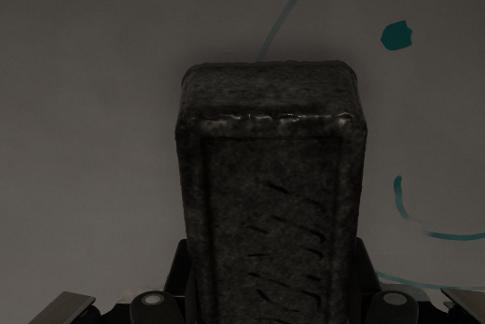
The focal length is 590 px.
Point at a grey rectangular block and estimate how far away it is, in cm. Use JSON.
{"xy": [256, 234], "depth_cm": 17.3}
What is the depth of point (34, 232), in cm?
22.5
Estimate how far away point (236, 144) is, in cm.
15.5
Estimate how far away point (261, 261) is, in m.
0.179
